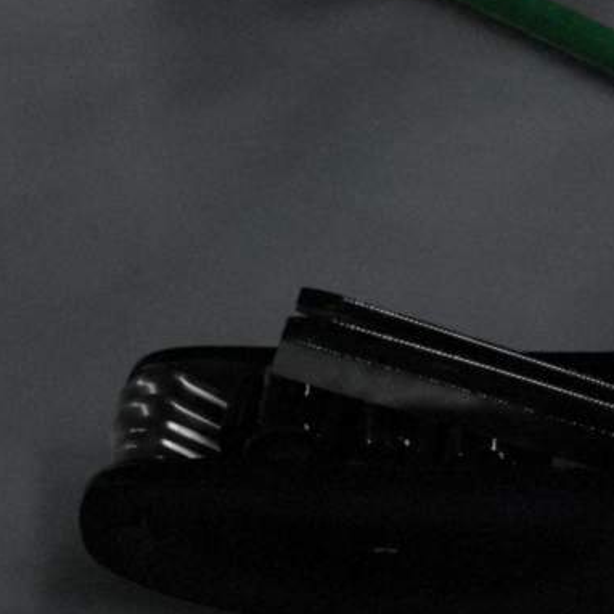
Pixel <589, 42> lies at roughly sixty-six centimetres from the camera.
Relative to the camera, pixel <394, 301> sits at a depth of fifty-eight centimetres.
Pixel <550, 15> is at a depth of sixty-seven centimetres.
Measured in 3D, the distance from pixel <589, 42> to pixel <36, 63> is eleven centimetres.
